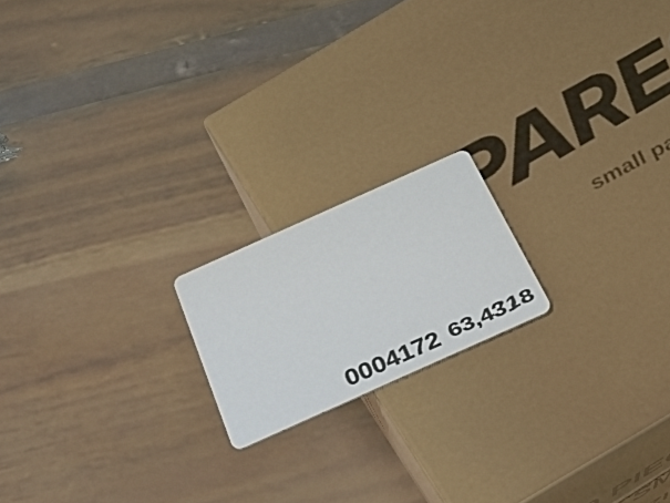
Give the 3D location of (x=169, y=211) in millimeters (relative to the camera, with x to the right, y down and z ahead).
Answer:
(-61, -15, 425)

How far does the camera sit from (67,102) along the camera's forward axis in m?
0.460

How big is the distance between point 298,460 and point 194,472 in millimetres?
35

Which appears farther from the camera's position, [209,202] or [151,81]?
[151,81]

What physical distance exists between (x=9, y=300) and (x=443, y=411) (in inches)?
8.13

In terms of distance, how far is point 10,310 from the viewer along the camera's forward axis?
0.417 metres

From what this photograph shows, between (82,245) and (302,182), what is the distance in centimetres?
13.9

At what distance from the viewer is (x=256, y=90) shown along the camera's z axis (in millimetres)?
335

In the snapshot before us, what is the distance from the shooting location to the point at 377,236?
300 millimetres

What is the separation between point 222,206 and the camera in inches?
16.58

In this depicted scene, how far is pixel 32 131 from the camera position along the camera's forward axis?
456mm

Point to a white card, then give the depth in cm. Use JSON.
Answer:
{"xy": [311, 291], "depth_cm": 29.6}

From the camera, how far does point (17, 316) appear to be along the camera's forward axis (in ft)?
1.361

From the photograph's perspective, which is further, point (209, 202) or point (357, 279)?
point (209, 202)

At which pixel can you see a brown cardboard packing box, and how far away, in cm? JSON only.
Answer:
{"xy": [578, 422], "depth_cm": 26.7}

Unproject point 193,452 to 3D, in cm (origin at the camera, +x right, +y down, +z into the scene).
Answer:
(-4.7, 6.7, 37.5)

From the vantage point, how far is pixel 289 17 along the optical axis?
0.459 metres

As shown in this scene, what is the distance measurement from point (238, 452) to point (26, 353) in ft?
0.297

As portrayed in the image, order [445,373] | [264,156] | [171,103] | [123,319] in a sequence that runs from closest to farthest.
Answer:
[445,373]
[264,156]
[123,319]
[171,103]
